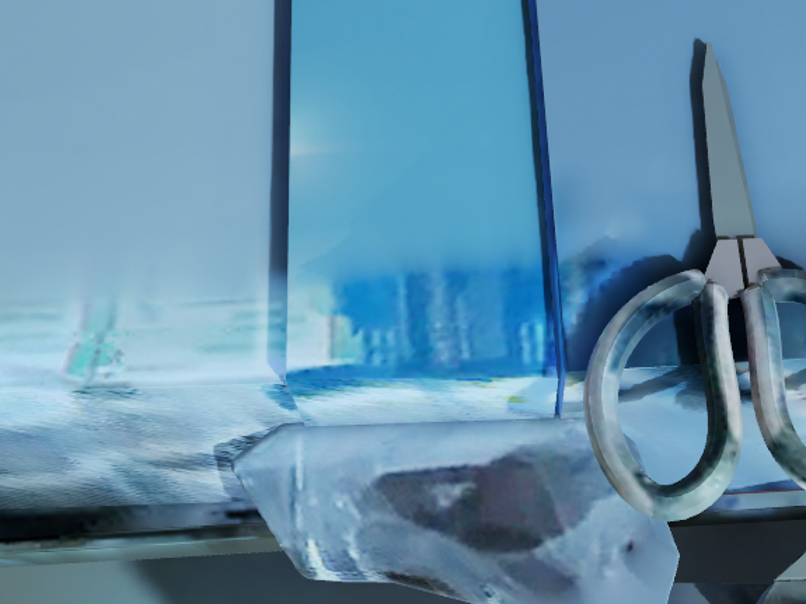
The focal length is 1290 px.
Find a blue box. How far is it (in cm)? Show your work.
Location: (387, 56)
Edge pixels: (288, 183), (542, 182)
Size in pixels = √((542 - 288)² + (183 - 182)²) = 254 px
Actual size ≈ 9.8 cm
Distance from the camera = focal length · actual size / size in pixels = 1290 · 9.8 / 254 = 49.8 cm
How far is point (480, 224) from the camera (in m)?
0.492
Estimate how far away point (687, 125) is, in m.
0.502
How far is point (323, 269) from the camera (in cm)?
48.4
